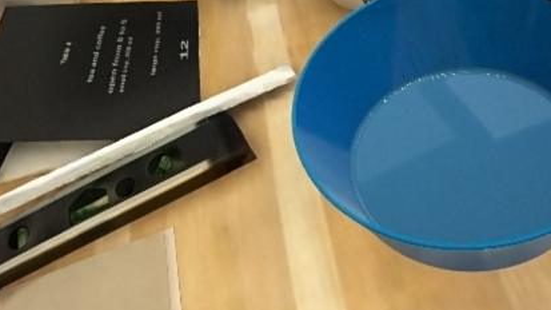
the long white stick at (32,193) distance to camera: 41.9 cm
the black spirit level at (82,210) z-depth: 41.3 cm
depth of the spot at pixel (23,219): 42.3 cm
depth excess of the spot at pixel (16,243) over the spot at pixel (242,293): 6.7 cm
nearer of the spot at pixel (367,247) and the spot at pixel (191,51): the spot at pixel (367,247)
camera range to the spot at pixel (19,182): 47.0 cm
